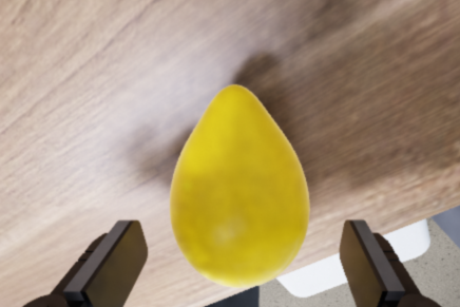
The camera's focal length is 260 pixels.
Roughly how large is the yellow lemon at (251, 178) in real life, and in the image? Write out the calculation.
Real size: about 6.3 cm
Edge pixels: (202, 276), (278, 125)
Apparent size = sqrt((278 - 202)^2 + (276 - 125)^2) = 169 px
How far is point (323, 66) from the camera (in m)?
0.114
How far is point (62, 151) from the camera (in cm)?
13.4
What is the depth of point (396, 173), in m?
0.140
